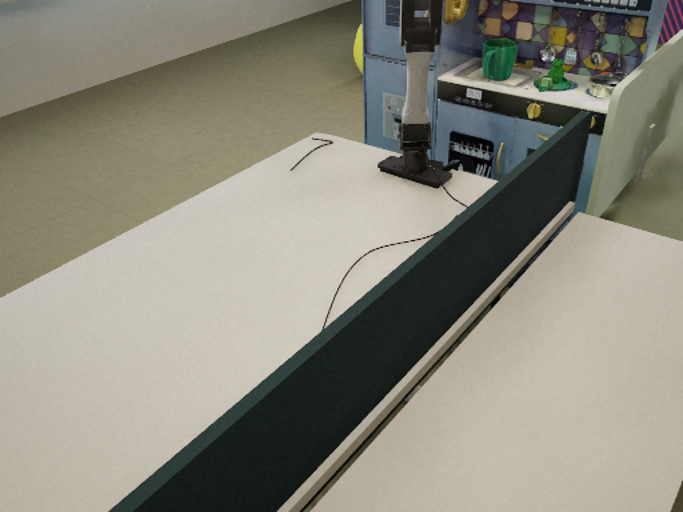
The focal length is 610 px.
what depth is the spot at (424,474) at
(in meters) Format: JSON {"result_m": 0.88}
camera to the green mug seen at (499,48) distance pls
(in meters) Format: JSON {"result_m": 1.72}
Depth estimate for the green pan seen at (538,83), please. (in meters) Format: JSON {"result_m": 1.71}
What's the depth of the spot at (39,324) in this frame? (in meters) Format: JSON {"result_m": 1.20}
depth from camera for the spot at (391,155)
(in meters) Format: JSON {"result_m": 1.75}
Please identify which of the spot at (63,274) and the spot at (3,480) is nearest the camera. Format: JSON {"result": "spot at (3,480)"}
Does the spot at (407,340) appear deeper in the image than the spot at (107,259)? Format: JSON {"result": false}
